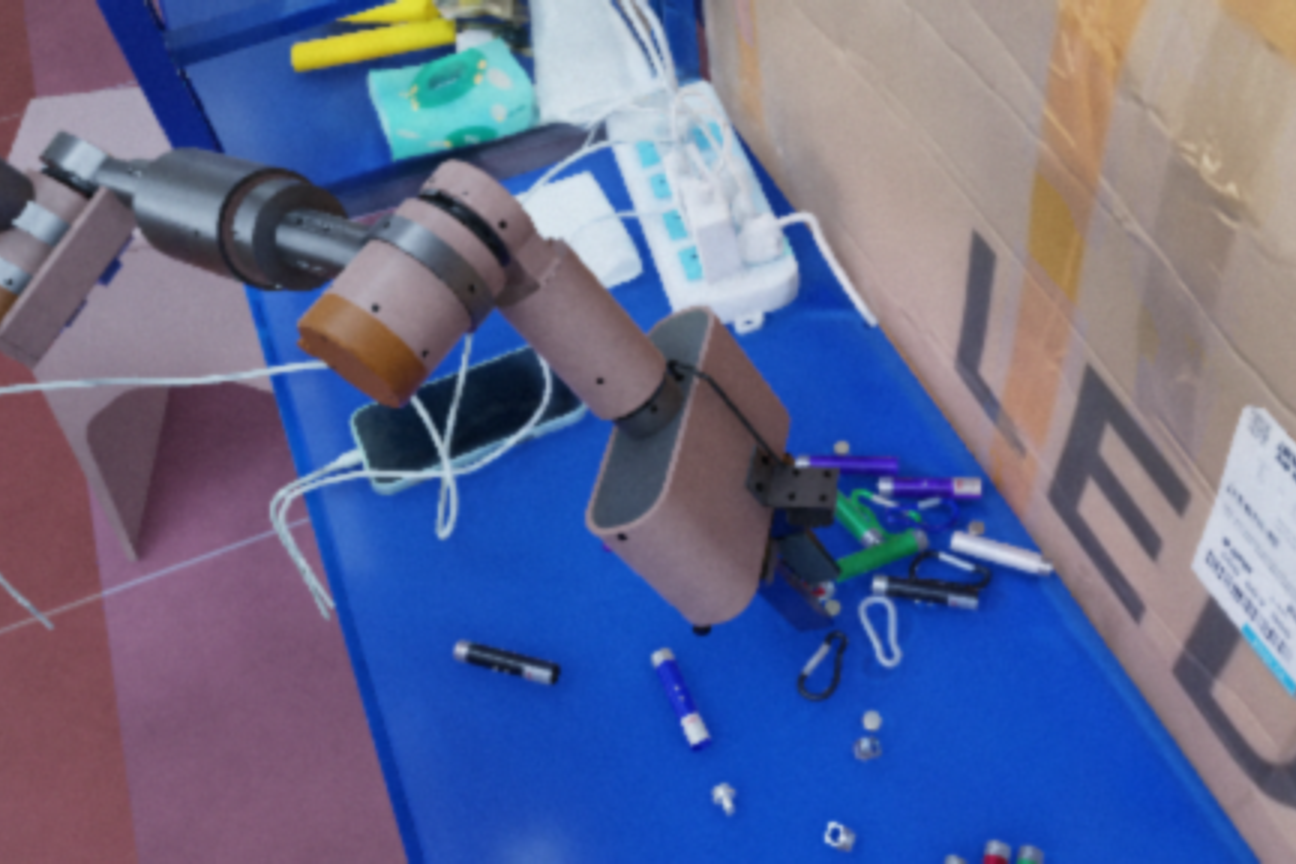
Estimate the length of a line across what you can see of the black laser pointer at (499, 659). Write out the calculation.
Actual span ≈ 6.2 cm
Endpoints: (456, 649), (557, 674)
Span in pixels = √((557 − 456)² + (674 − 649)²) = 104 px
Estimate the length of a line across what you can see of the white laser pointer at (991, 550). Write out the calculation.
Actual span ≈ 5.9 cm
Endpoints: (954, 539), (1052, 568)
Span in pixels = √((1052 − 954)² + (568 − 539)²) = 102 px
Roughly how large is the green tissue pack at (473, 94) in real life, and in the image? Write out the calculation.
Actual span ≈ 12.3 cm
Endpoints: (381, 119), (527, 80)
Span in pixels = √((527 − 381)² + (119 − 80)²) = 151 px
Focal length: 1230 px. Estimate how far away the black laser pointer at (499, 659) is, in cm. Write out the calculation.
Distance = focal length × actual span ÷ span in pixels = 1230 × 6.2 ÷ 104 = 73.3 cm
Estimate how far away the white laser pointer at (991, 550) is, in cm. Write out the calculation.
Distance = focal length × actual span ÷ span in pixels = 1230 × 5.9 ÷ 102 = 71.1 cm
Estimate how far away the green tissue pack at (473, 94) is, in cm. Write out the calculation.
Distance = focal length × actual span ÷ span in pixels = 1230 × 12.3 ÷ 151 = 100.2 cm
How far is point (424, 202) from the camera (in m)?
0.501
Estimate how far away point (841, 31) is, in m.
0.748
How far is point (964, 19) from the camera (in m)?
0.603
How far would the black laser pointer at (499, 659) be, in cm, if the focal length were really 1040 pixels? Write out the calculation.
Distance = focal length × actual span ÷ span in pixels = 1040 × 6.2 ÷ 104 = 62.0 cm
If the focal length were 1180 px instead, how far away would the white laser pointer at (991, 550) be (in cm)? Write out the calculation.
Distance = focal length × actual span ÷ span in pixels = 1180 × 5.9 ÷ 102 = 68.3 cm
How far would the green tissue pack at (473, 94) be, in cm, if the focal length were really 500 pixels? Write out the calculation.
Distance = focal length × actual span ÷ span in pixels = 500 × 12.3 ÷ 151 = 40.7 cm
